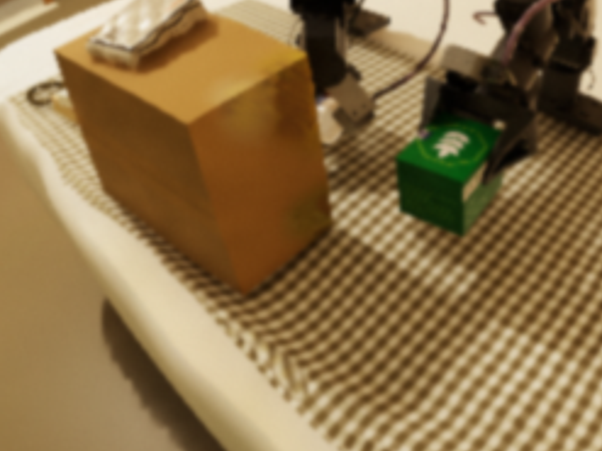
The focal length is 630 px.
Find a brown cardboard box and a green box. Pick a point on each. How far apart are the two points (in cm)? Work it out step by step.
Brown cardboard box: at (240, 208), depth: about 62.7 cm
Green box: at (444, 181), depth: about 59.7 cm
Difference in the image plane: about 20.4 cm
Depth difference = 62.7 - 59.7 = 3.0 cm
Total distance = sqrt(difference in the image plane^2 + depth difference^2) = sqrt(20.4^2 + 3.0^2) = 20.6 cm
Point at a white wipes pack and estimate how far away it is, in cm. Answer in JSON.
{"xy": [142, 15], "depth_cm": 63.0}
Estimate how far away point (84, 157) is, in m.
0.876
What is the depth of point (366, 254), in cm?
73.5
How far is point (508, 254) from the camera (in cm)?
72.6
